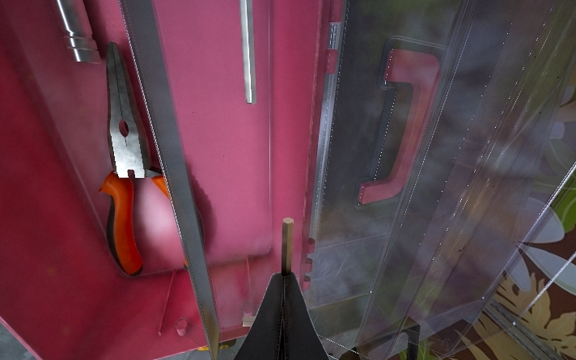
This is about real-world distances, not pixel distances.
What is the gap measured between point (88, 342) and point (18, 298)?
0.064 metres

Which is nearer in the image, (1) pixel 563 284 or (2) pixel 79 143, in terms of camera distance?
(2) pixel 79 143

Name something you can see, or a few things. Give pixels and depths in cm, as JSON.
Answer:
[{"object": "metal cylinder", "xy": [83, 43], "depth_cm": 11.1}]

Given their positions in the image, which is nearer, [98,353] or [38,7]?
[38,7]

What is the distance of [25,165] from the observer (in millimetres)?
119

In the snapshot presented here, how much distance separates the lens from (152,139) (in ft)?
0.492

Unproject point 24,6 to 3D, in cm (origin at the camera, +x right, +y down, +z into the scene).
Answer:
(-12.8, -8.4, 11.0)

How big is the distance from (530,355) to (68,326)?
29.95 inches

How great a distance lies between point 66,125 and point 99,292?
0.123m

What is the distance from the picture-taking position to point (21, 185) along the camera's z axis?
0.382 feet

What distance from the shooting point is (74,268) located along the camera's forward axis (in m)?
0.147

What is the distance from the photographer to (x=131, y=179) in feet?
0.520

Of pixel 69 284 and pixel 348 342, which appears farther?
pixel 348 342

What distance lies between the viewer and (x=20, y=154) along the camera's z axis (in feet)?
0.384

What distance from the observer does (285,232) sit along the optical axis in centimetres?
8.0

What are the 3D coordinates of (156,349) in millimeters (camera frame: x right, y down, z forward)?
(-89, 117, 151)

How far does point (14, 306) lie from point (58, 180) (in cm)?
6.8

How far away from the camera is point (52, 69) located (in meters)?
0.122
